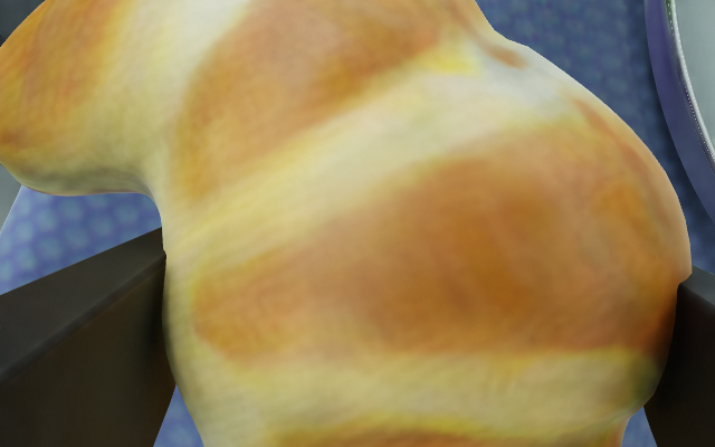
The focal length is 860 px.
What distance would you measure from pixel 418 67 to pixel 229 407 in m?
0.042

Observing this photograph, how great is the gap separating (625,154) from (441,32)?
0.025 metres

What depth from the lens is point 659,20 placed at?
16.3 centimetres

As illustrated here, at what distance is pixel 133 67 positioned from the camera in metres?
0.097

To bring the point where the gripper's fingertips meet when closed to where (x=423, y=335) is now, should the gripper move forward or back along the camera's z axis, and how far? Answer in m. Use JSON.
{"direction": "back", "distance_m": 0.029}

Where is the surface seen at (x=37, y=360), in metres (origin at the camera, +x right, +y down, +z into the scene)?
(-0.025, 0.011, 0.068)

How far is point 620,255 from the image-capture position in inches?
3.54

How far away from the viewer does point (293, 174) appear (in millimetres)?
89

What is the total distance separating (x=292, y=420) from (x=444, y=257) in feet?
0.075

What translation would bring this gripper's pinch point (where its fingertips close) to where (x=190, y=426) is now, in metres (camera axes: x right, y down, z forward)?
(-0.039, 0.031, 0.050)

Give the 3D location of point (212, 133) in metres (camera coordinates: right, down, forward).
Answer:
(-0.016, -0.010, 0.093)

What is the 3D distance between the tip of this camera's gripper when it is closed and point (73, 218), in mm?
81

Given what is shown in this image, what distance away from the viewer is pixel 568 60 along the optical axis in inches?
7.04

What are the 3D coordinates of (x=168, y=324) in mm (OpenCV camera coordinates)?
(-21, 11, 93)

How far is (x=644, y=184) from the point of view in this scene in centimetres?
9.5

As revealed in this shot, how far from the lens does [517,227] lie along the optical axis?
8.6cm

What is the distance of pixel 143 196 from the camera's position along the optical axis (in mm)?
167

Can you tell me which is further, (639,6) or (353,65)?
(639,6)

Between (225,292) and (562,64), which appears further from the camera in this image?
(562,64)

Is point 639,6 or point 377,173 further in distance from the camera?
point 639,6

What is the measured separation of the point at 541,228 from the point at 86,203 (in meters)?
0.107

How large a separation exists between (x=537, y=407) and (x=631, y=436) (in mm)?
96

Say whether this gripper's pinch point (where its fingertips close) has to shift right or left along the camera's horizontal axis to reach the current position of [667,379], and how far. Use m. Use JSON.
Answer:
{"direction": "right", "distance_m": 0.029}

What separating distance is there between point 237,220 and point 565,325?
3.5cm

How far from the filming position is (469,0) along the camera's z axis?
0.103 m
